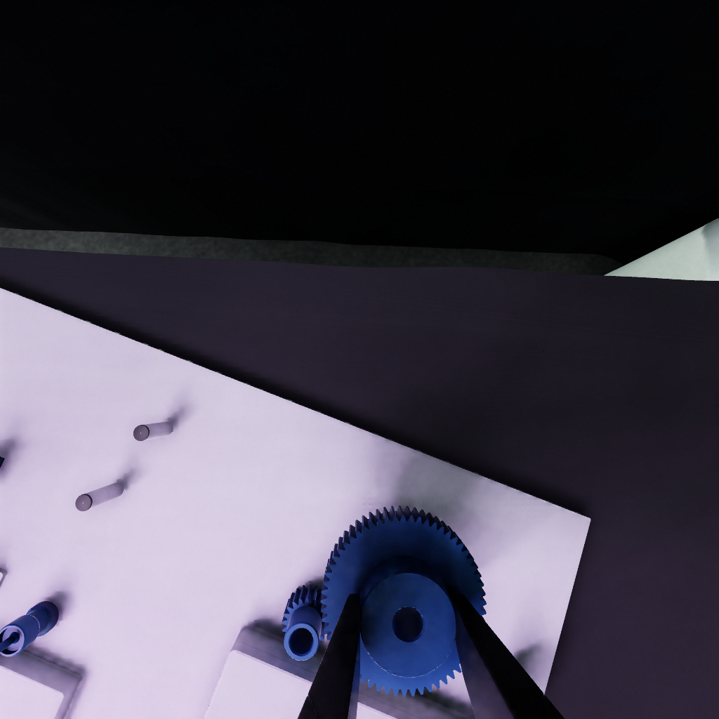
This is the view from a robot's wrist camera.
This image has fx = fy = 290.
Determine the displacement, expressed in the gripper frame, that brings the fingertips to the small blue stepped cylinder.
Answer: Left 169 mm, down 40 mm, forward 29 mm
